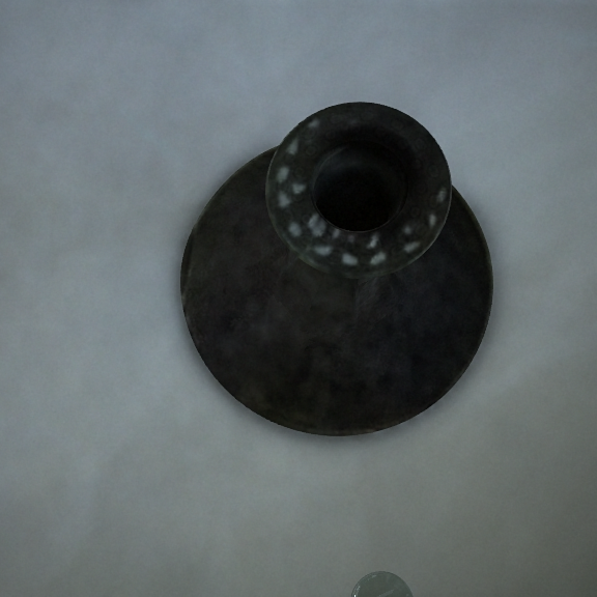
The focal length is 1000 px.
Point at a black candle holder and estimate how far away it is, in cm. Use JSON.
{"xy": [361, 290], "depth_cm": 27.8}
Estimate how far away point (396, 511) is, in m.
0.300
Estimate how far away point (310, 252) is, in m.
0.223
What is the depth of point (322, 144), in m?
0.228
